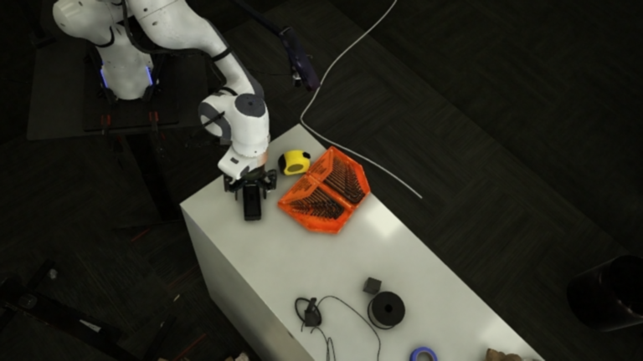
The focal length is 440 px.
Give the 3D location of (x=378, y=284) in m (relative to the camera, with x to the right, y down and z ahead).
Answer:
(0.149, 0.274, 1.146)

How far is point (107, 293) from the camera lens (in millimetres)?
2091

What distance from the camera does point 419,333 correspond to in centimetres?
114.9

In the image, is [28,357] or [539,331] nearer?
[28,357]

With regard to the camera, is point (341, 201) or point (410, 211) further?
point (410, 211)

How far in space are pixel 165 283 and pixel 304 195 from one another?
1225 millimetres

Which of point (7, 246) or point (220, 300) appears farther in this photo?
point (7, 246)

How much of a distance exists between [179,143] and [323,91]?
3.220 feet

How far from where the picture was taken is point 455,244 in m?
2.48

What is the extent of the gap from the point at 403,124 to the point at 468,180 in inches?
21.44

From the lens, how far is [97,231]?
2227 mm

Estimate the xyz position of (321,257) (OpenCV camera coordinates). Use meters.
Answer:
(-0.001, 0.215, 1.210)

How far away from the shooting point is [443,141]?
111.17 inches

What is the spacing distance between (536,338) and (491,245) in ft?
1.73

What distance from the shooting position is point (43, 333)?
77.68 inches

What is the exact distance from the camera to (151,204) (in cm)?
234.0

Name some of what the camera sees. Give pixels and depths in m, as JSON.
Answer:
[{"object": "orange container", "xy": [314, 189], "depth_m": 1.292}, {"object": "dark elongated block", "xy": [249, 213], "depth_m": 1.213}]

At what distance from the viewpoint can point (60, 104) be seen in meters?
1.47
